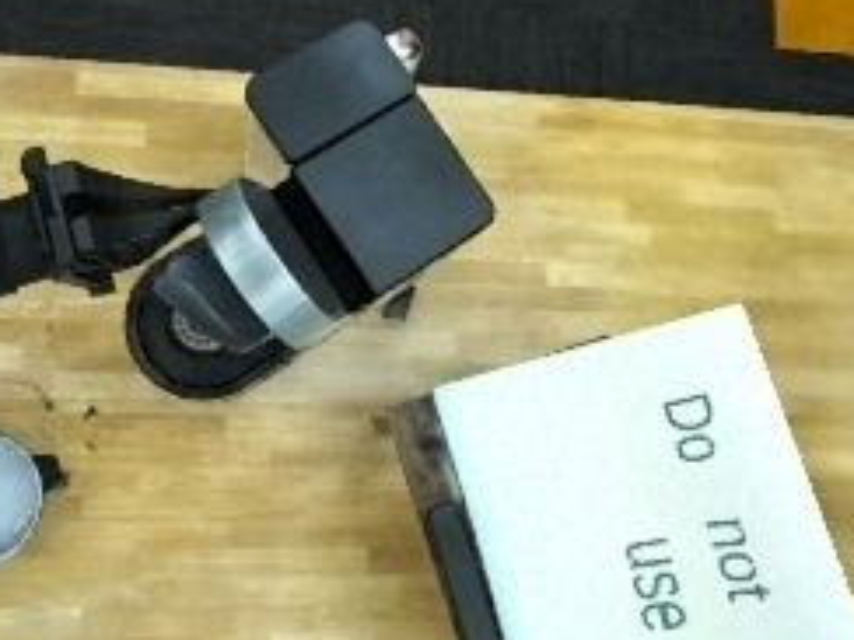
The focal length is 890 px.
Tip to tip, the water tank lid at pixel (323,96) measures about 12 centimeters.
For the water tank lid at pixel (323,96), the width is 8 centimeters.
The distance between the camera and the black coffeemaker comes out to 67 centimeters.
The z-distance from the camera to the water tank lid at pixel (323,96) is 69 centimeters.
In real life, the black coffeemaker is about 29 centimeters long.
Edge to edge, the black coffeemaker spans 14 centimeters.
